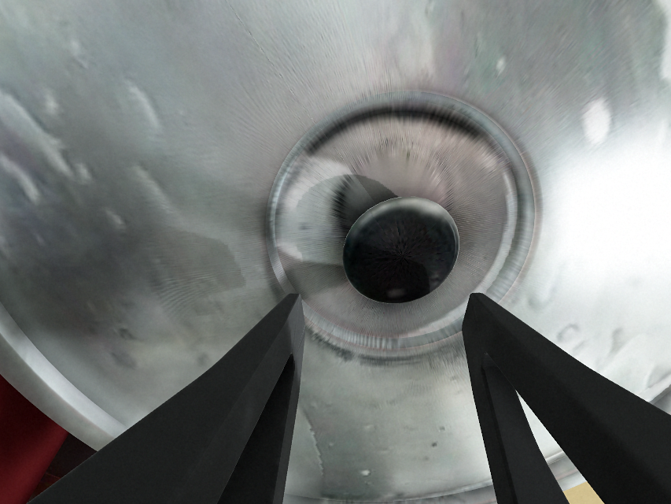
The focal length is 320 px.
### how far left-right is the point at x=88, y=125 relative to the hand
That's 8.2 cm to the left.

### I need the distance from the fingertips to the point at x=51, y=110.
The point at x=51, y=110 is 10.7 cm away.

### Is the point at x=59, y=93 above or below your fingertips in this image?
In the image, the point at x=59, y=93 is above the fingertips.

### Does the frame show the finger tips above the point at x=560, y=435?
Yes.

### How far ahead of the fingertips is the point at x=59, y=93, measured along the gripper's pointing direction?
Close to 3.4 cm.

